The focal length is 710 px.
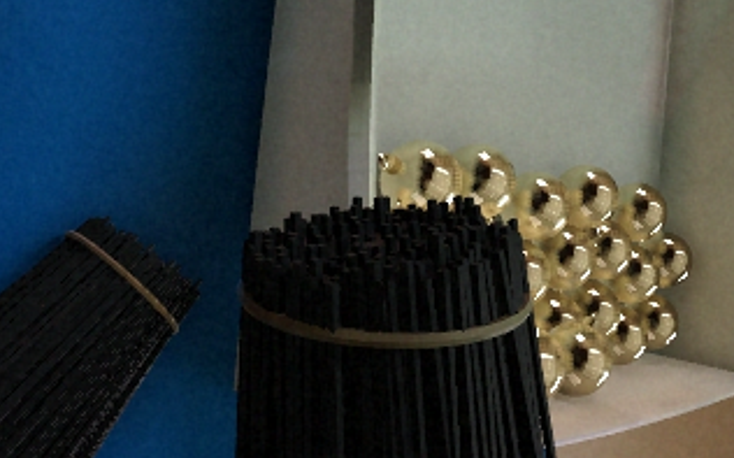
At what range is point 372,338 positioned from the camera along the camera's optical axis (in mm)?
82

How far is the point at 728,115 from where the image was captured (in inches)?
14.68

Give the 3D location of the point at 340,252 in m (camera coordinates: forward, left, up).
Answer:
(0.095, 0.003, -0.003)

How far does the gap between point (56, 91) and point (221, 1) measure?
0.060 metres

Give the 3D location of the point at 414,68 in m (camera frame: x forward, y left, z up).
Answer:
(0.281, -0.019, 0.064)

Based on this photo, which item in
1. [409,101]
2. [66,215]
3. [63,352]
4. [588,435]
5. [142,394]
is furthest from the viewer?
[409,101]

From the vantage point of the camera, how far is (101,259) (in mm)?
195

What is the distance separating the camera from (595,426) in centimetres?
26.7

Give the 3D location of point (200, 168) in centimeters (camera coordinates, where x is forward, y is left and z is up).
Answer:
(23.4, 5.4, 2.0)

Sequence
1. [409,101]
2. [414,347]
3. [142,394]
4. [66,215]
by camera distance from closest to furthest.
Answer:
[414,347], [66,215], [142,394], [409,101]

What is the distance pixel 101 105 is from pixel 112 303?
0.060m

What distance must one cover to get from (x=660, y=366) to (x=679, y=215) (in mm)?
87

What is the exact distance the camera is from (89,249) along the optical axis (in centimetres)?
19.6

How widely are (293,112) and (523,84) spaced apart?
0.458 feet

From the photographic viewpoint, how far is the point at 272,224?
0.767ft

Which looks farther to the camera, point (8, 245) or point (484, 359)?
point (8, 245)

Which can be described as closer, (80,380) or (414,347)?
(414,347)

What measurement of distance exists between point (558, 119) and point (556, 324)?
10.0 centimetres

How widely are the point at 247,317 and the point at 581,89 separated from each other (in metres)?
0.294

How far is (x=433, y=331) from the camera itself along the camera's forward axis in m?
0.083

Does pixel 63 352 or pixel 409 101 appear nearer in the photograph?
pixel 63 352

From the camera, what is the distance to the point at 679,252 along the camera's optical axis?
372mm

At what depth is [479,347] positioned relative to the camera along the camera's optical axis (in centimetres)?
8.7
